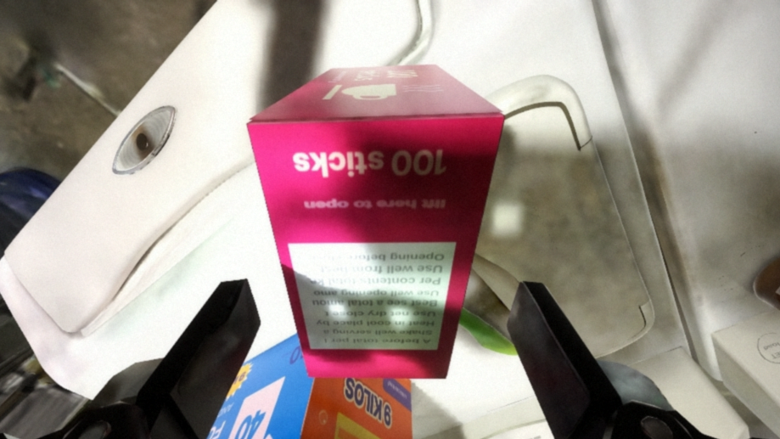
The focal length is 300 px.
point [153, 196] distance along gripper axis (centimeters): 17.2
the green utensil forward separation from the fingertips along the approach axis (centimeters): 12.6
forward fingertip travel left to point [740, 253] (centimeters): 15.0
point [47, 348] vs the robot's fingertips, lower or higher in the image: lower
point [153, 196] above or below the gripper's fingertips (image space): above
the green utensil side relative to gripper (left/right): right
